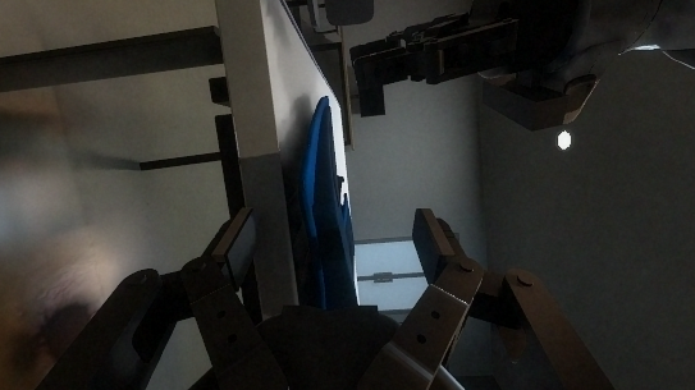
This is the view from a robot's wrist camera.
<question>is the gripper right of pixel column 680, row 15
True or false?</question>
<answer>False</answer>
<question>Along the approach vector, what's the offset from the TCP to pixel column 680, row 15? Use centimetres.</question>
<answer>About 8.5 cm</answer>
